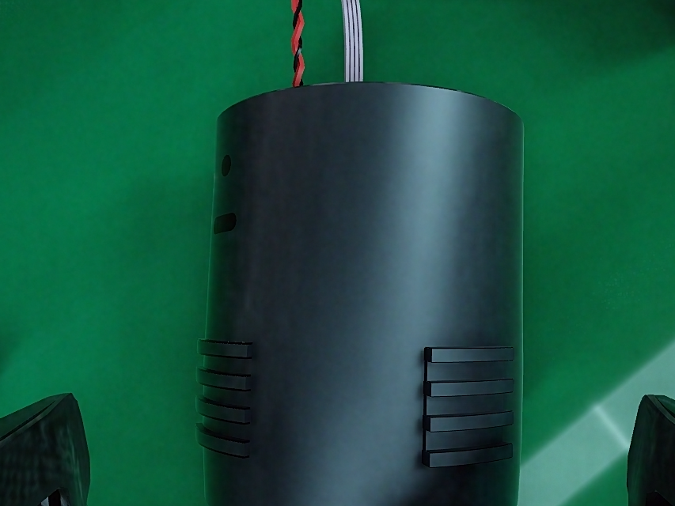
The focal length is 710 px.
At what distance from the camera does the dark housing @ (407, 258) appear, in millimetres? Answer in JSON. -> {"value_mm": 101}
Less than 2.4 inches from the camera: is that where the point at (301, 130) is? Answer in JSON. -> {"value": false}
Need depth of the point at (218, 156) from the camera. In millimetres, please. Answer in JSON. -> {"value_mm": 119}
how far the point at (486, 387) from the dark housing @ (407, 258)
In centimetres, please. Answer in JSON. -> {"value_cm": 2.2}
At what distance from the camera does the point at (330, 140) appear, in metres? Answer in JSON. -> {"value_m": 0.103}
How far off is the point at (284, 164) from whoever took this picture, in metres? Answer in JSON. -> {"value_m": 0.105}
